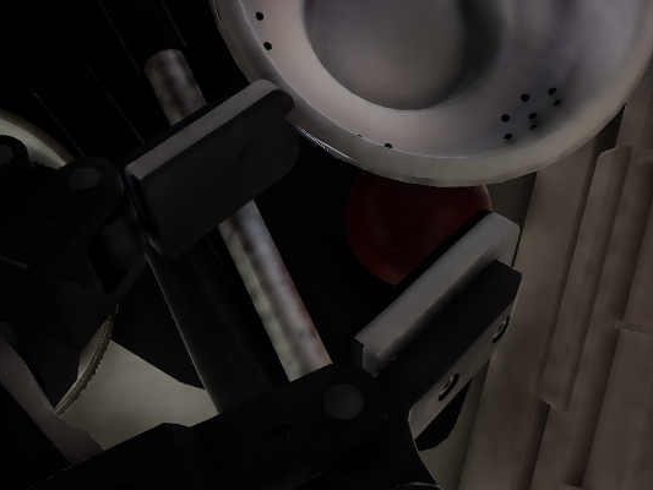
So which is further, point (211, 260) or point (645, 249)?
point (211, 260)
Tell me how far into the scene the utensil @ (292, 342) sits, measured from the camera. Give it in cm.
16.8
Is point (301, 272) further away from the camera than point (219, 368)?
Yes.
